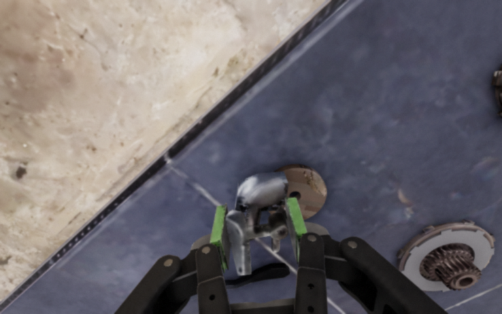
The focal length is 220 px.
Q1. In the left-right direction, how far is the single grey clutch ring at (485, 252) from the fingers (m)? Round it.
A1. 0.27 right

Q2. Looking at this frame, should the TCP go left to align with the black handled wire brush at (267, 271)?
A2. No

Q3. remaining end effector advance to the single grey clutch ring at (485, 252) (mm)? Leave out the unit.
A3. 55

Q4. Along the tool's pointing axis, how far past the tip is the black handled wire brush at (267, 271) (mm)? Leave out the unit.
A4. 54

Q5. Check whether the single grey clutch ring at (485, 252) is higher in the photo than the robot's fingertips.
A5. No

